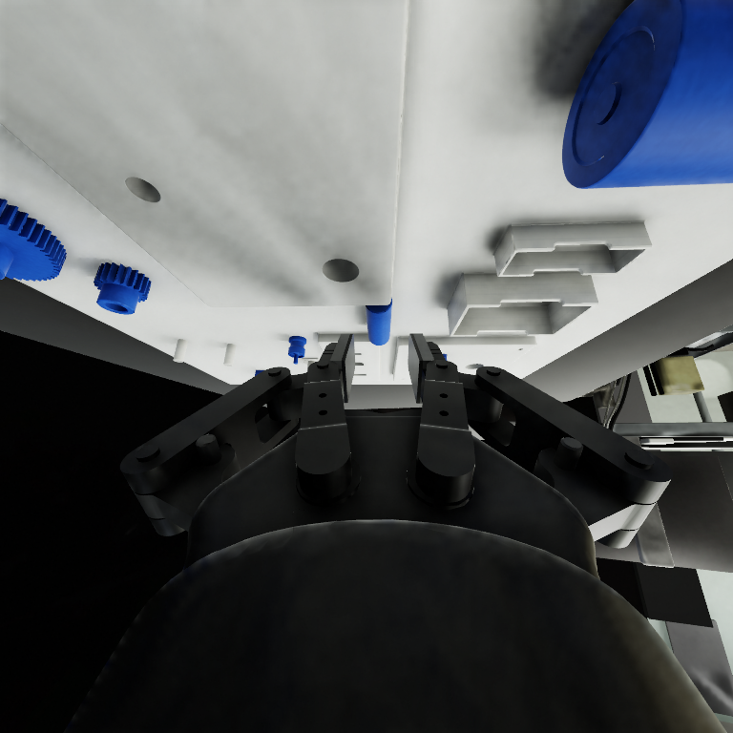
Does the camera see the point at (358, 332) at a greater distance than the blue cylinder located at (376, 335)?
Yep.
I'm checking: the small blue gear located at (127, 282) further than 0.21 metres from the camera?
Nope.
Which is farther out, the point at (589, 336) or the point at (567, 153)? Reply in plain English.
The point at (589, 336) is the more distant one.
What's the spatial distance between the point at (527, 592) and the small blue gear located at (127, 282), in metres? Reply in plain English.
approx 0.198 metres
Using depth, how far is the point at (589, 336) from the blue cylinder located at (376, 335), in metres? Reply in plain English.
Close to 0.176 metres.
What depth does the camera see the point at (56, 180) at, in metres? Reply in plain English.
Roughly 0.103 metres.
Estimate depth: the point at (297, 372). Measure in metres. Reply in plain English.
0.334 metres from the camera.
